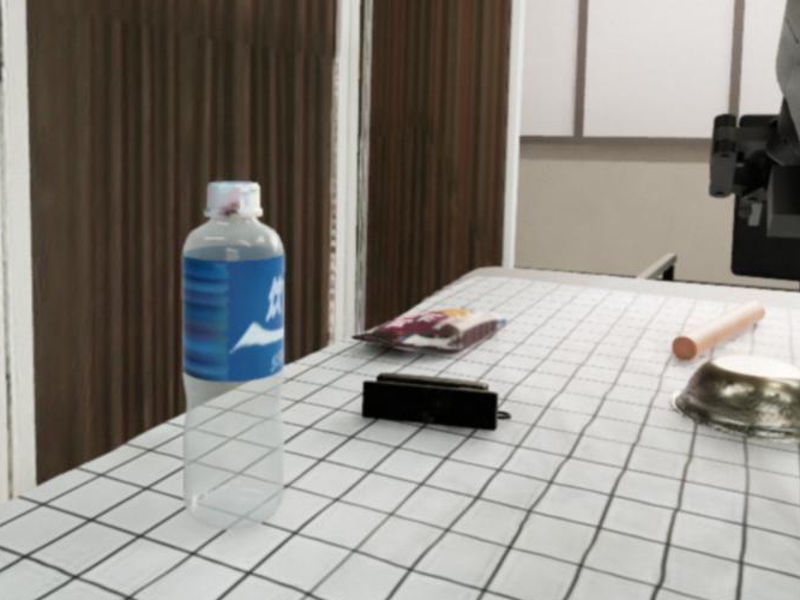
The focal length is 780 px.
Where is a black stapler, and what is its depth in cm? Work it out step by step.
Pixel: (398, 388)
Edge pixels: (362, 393), (497, 407)
Size in the image = √((497 − 362)² + (407 − 393)²) = 136 px
True size ≈ 10.9 cm
Depth = focal length × true size ÷ size in the image = 780 × 10.9 ÷ 136 = 62.5 cm
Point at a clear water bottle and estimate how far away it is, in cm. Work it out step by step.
Pixel: (220, 328)
Edge pixels: (233, 218), (233, 529)
Size in the image = 529 − 218 = 311 px
True size ≈ 18.0 cm
Depth = focal length × true size ÷ size in the image = 780 × 18.0 ÷ 311 = 45.1 cm
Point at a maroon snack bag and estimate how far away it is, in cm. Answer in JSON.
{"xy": [458, 324], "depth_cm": 83.5}
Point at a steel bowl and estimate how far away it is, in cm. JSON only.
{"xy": [768, 413], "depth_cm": 61.2}
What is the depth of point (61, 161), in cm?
60.4
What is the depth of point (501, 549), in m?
0.443
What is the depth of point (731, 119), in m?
0.437
